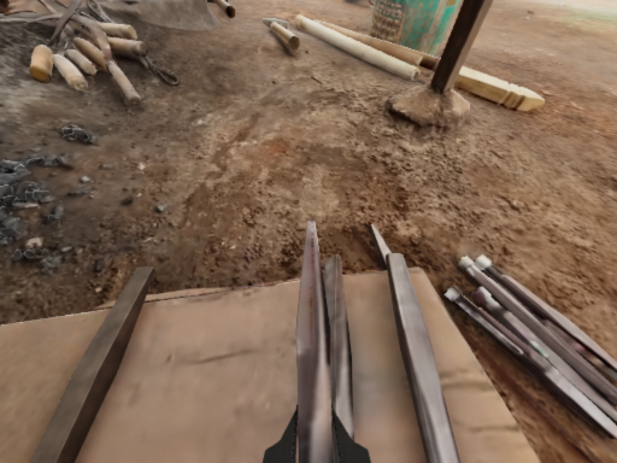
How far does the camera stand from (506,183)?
51.0 centimetres

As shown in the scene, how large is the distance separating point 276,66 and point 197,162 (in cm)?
49.7

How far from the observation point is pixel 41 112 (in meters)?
0.561

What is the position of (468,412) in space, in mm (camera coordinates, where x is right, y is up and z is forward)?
(109, -123, 166)

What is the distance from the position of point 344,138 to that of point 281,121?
170mm

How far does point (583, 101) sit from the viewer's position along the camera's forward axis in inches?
31.15

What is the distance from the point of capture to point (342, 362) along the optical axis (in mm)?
167

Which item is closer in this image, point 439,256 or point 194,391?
point 194,391

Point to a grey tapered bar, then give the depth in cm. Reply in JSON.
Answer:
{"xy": [310, 438], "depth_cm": 11.3}

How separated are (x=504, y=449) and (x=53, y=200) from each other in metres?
0.673

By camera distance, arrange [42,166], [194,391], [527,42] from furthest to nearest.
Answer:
1. [527,42]
2. [42,166]
3. [194,391]

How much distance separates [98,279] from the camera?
1.238 ft

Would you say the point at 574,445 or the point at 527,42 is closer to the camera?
the point at 574,445

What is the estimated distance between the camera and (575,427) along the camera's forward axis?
273 mm

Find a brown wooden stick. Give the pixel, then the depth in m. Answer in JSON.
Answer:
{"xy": [381, 46], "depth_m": 0.858}

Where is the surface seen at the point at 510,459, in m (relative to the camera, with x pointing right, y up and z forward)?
(0.125, -0.141, 0.151)

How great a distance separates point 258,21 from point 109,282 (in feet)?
4.463

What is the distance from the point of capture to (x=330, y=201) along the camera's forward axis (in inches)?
19.15

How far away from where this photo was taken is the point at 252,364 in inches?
7.29
